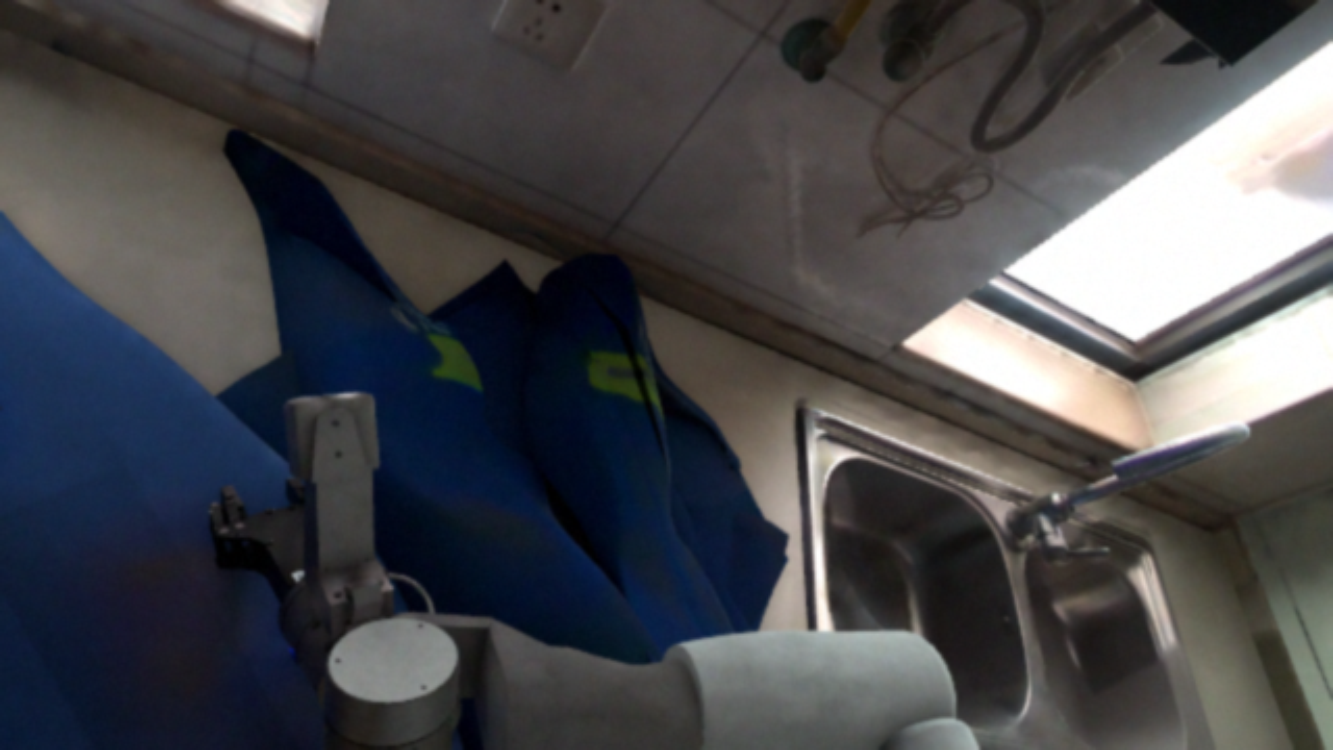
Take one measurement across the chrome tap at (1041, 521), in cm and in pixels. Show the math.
Real span ≈ 9.9 cm
Edge pixels: (1012, 532), (1074, 509)
Span in pixels = √((1074 - 1012)² + (532 - 509)²) = 66 px
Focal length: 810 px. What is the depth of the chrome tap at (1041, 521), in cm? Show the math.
Depth = focal length × real span / span in pixels = 810 × 9.9 / 66 = 121.5 cm
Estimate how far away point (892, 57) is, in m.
0.72
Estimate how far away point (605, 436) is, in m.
0.81
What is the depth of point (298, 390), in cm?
75.9
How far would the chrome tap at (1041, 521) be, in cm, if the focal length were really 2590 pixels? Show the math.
Depth = focal length × real span / span in pixels = 2590 × 9.9 / 66 = 388.5 cm
